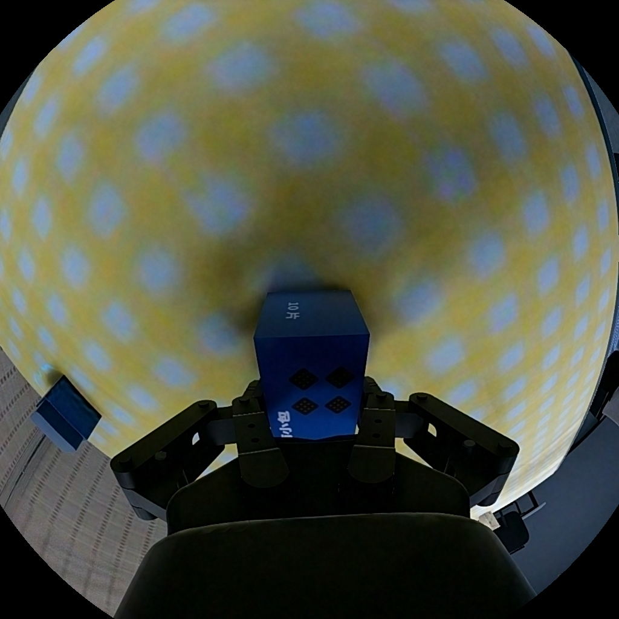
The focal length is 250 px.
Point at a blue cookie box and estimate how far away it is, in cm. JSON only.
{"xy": [301, 397], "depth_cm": 11.2}
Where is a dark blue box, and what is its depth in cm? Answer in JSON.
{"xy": [63, 413], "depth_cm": 15.2}
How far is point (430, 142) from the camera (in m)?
0.10
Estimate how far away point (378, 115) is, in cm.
9.7
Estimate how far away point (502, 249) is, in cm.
12.8
